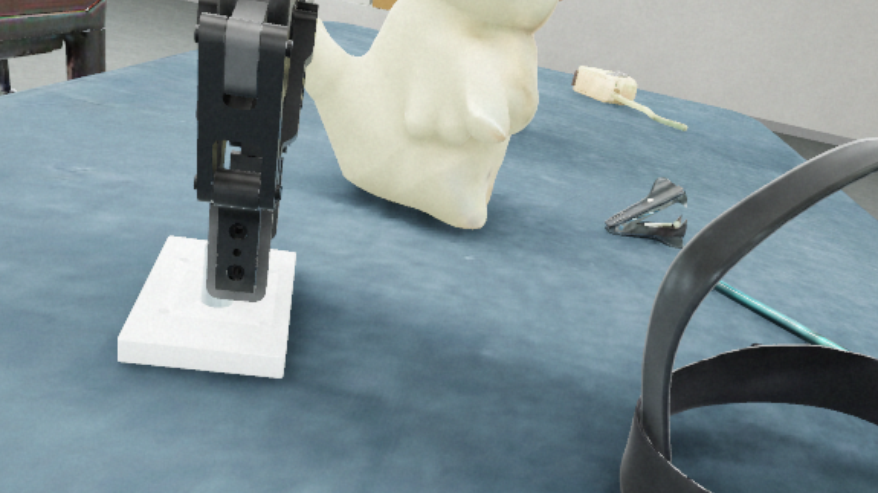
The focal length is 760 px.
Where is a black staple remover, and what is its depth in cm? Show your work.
Pixel: (675, 231)
Opposite edges: (643, 237), (656, 178)
Size in the image = √((656 - 643)² + (237 - 178)²) = 60 px
Physical size ≈ 4.3 cm
Distance = focal length × physical size / size in the image = 760 × 4.3 / 60 = 54.5 cm
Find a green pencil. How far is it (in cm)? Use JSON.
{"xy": [724, 287], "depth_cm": 45.6}
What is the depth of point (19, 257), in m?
0.334
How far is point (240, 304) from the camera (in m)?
0.312
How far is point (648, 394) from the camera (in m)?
0.246
